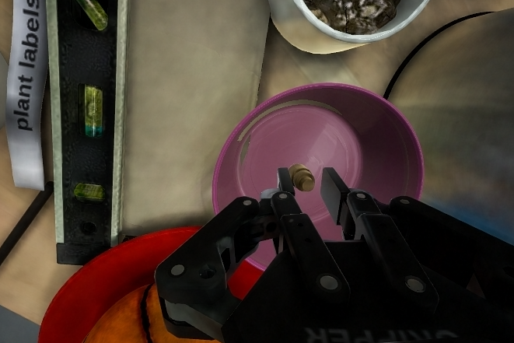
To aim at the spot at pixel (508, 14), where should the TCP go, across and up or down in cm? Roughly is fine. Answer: Shift it 11 cm right and 10 cm up.
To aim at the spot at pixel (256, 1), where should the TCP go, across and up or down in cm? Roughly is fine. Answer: Shift it 3 cm left and 11 cm up.
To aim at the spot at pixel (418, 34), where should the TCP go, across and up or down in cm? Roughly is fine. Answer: Shift it 8 cm right and 9 cm up.
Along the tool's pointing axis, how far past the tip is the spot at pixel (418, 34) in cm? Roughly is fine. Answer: Looks like 5 cm.
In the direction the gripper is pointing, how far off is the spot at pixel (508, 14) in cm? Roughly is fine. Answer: Something like 1 cm.
